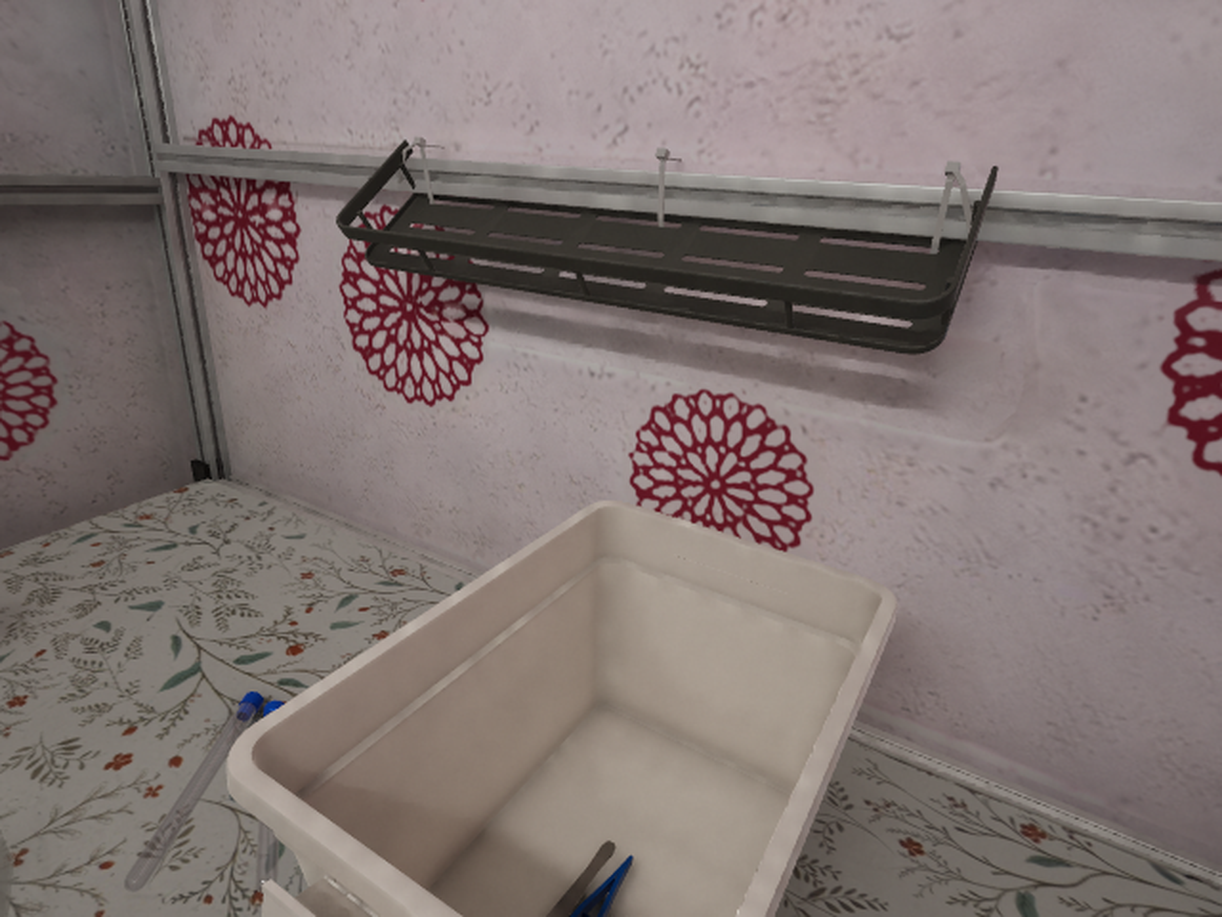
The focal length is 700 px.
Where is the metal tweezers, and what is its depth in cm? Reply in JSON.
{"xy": [569, 898], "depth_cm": 42.5}
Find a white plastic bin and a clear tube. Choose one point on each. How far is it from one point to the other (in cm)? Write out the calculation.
White plastic bin: at (636, 637), depth ≈ 55.9 cm
Clear tube: at (186, 799), depth ≈ 46.8 cm
Difference across the image ≈ 31.5 cm
Depth difference = 55.9 − 46.8 = 9.1 cm
Total distance = √(difference across the image² + depth difference²) = √(31.5² + 9.1²) = 32.8 cm
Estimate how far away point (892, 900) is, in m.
0.442
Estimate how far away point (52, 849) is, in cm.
44.5
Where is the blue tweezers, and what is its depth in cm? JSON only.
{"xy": [615, 879], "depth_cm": 43.3}
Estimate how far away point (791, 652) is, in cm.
49.3
